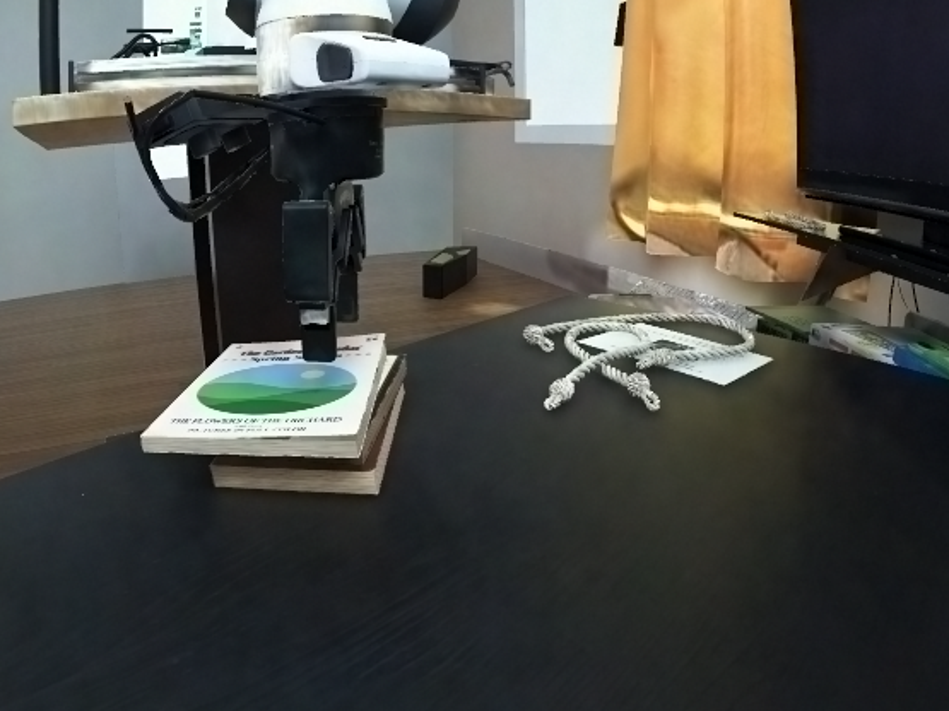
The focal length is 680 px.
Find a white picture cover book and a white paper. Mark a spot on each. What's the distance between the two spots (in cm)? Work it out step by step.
White picture cover book: at (293, 395), depth ≈ 44.2 cm
White paper: at (712, 370), depth ≈ 61.2 cm
Gap in the image plane ≈ 37.4 cm
Depth gap = 61.2 - 44.2 = 17.0 cm
Distance = √(gap in the image plane² + depth gap²) = √(37.4² + 17.0²) = 41.1 cm
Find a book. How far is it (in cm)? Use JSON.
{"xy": [303, 479], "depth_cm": 40.9}
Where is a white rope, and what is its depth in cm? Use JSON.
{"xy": [638, 385], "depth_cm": 53.9}
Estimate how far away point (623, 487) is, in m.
0.409
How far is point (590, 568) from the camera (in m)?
0.331
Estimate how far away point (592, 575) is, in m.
0.325
